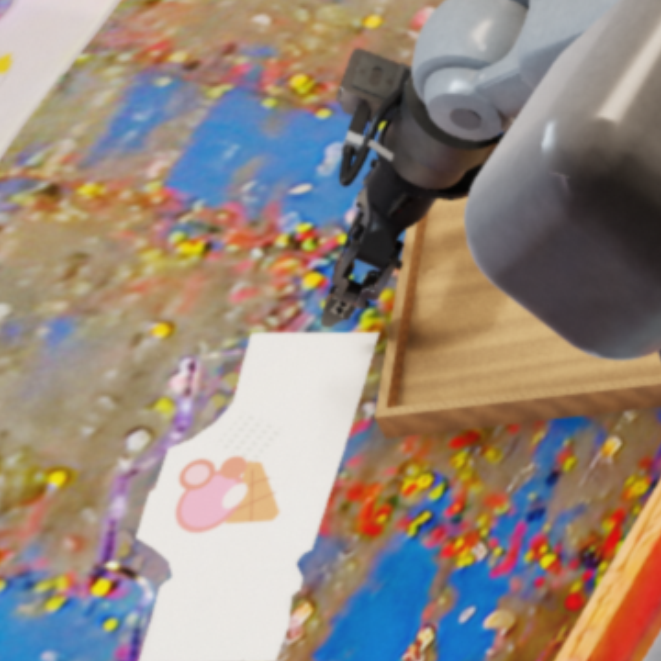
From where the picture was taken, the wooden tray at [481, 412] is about 2.51m away.
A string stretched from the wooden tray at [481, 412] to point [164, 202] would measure 0.41m.
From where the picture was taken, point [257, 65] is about 2.88m away.
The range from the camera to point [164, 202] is 2.81m.
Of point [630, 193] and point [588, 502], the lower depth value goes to point [630, 193].
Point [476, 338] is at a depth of 2.57m.
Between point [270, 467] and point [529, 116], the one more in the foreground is point [529, 116].
